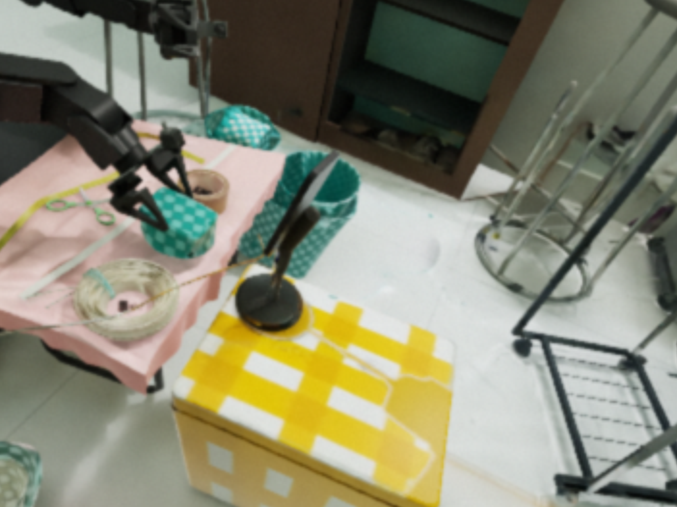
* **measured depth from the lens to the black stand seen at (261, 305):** 0.691 m
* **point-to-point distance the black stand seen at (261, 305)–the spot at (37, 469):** 0.437 m
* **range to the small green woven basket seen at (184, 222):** 0.754 m
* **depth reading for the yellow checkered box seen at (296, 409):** 0.586 m
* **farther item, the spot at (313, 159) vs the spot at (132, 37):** the spot at (132, 37)
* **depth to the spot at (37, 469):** 0.664 m
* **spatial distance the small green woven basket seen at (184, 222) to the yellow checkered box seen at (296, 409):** 0.365 m
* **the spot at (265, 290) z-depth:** 0.716 m
